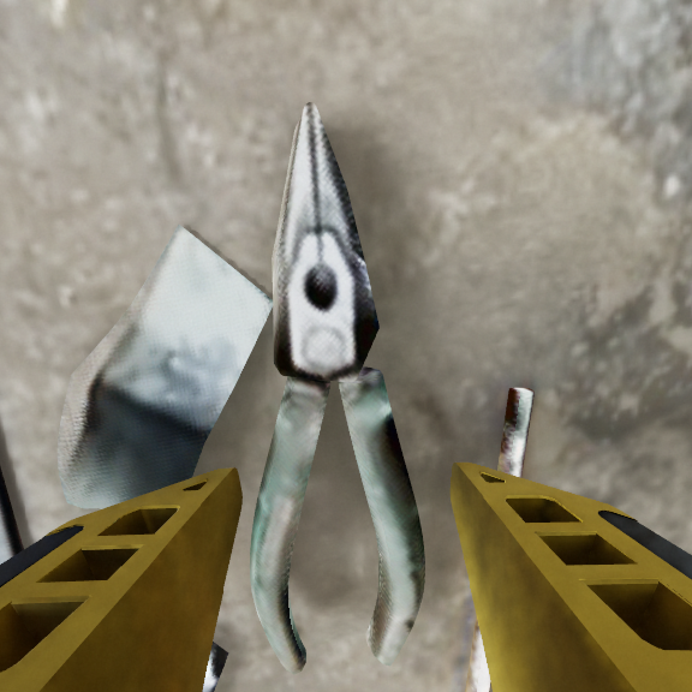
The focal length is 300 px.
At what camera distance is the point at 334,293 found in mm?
76

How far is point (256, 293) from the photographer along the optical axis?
0.089 metres

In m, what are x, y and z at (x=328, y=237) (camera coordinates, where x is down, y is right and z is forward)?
(-0.028, -0.004, 0.074)

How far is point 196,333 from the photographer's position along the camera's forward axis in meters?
0.090

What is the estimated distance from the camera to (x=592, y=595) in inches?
1.65

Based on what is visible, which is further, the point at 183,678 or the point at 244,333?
the point at 244,333

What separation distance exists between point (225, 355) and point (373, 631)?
103 mm

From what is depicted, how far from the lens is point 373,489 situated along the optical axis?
8.8 centimetres

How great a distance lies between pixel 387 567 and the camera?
9.5 cm

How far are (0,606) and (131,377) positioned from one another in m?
0.055

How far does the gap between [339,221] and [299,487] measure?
0.071 m

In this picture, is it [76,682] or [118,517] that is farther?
[118,517]

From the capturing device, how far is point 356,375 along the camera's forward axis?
0.080 m

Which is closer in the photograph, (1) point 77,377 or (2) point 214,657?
(1) point 77,377

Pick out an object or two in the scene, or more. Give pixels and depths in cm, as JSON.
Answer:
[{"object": "pliers", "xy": [335, 293], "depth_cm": 7.6}]

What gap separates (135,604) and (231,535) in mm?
40

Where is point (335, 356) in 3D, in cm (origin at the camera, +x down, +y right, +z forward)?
(0.2, -0.3, 7.9)

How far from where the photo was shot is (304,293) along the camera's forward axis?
76 mm
